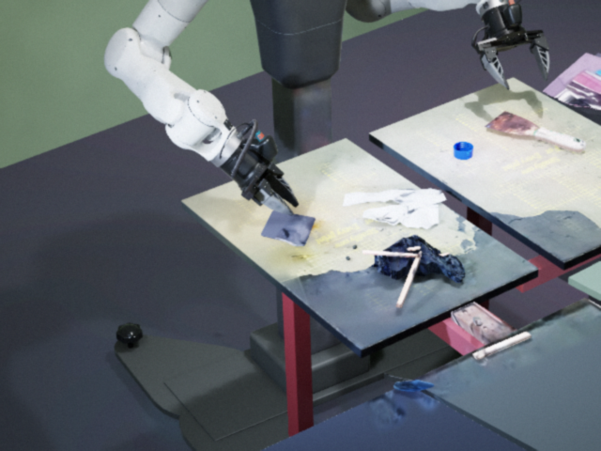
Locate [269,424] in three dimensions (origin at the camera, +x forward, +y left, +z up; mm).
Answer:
(3717, 70, -458)

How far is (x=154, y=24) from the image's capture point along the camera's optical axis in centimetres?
322.4

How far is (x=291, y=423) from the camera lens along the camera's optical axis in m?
3.410

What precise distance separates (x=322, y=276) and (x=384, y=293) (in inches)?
4.90

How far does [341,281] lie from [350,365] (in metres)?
0.928

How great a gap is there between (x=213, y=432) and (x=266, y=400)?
0.533 feet

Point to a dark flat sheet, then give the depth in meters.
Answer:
[286,228], 3.070 meters

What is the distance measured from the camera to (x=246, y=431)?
3697mm

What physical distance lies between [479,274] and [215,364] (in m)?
1.143

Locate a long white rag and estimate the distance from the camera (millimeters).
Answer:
(407, 194), 3153 millimeters

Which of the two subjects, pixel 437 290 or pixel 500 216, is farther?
pixel 500 216

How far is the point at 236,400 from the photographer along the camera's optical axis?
3787mm

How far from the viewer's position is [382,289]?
2.895 m

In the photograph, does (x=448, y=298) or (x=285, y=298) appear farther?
(x=285, y=298)

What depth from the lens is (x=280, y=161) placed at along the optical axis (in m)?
3.572

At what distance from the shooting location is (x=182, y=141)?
304.1 cm

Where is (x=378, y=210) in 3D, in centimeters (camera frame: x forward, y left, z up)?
(310.2, -15.1, 2.8)

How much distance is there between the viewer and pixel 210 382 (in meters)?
3.847

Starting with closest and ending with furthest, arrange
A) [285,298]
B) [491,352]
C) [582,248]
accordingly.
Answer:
[491,352] → [582,248] → [285,298]
